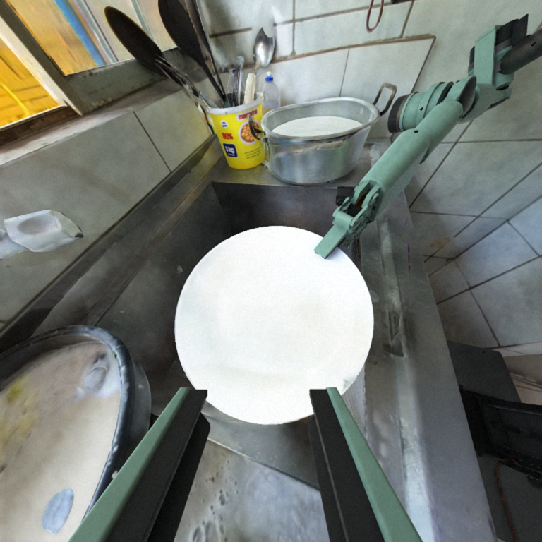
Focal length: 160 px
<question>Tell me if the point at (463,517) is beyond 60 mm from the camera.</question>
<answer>yes</answer>
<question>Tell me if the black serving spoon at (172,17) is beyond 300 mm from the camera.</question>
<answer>yes</answer>
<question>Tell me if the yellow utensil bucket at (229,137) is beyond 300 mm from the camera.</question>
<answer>yes</answer>
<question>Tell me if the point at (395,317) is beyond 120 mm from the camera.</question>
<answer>yes</answer>
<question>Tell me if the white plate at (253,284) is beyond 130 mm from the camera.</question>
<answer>yes</answer>
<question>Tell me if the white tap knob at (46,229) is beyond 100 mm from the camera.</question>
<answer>yes</answer>
